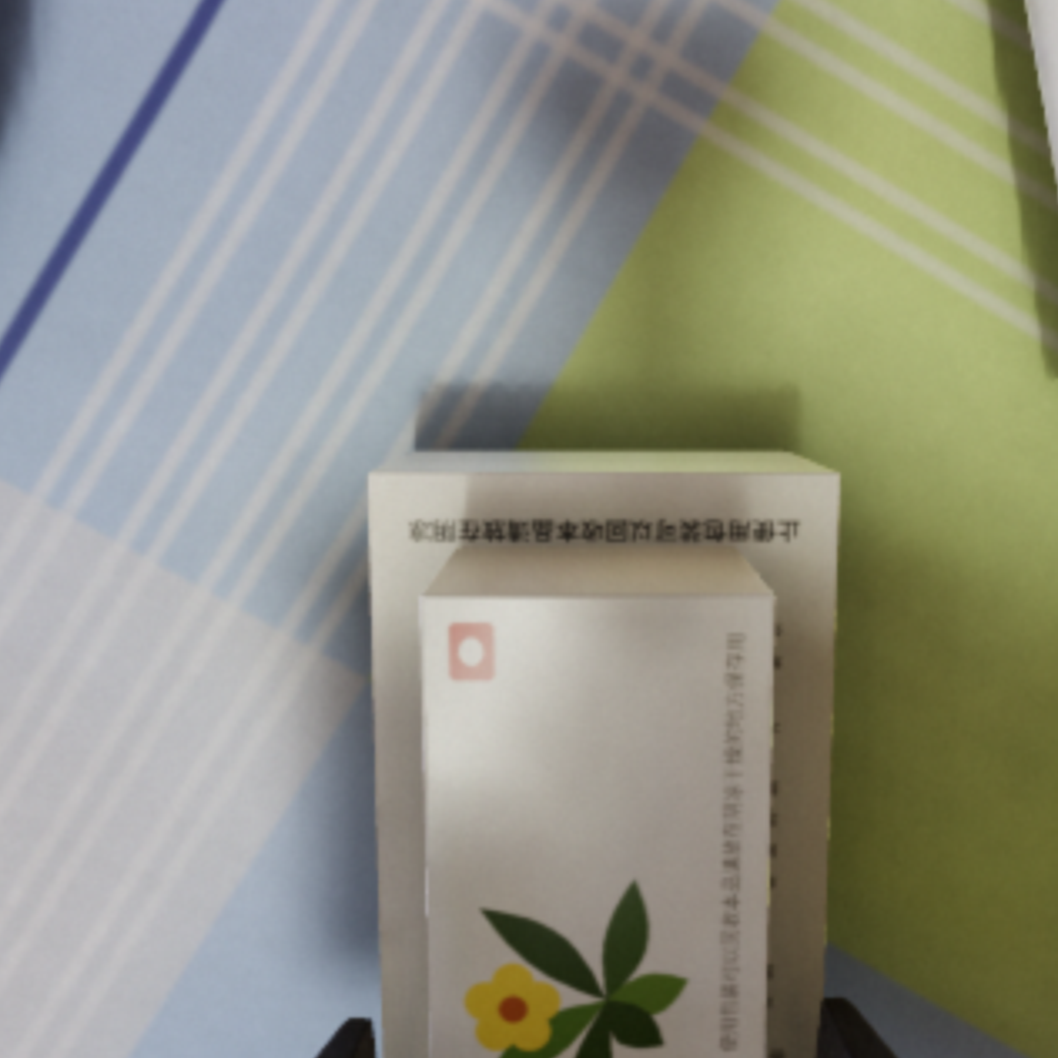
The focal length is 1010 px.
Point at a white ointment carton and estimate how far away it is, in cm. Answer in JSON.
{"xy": [570, 1029], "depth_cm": 10.7}
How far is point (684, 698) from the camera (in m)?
0.10
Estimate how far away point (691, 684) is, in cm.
10.3
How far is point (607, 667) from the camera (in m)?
0.10
